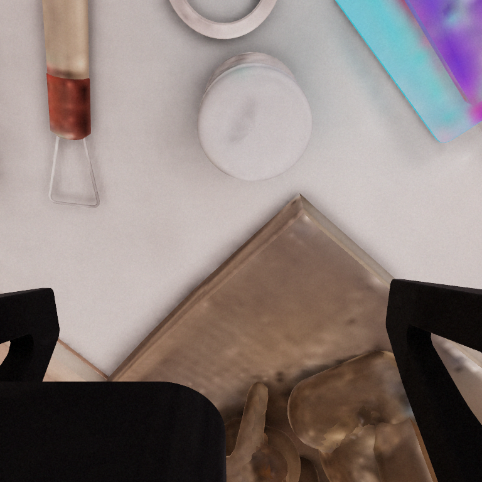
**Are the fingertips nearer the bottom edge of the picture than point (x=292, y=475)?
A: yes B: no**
B: no

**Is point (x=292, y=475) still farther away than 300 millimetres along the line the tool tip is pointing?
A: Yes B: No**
B: No

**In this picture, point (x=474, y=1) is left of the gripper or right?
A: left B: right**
B: right

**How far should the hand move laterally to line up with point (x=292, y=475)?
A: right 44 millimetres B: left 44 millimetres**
A: right 44 millimetres

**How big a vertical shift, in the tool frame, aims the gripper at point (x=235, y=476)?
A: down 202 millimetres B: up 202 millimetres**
A: down 202 millimetres

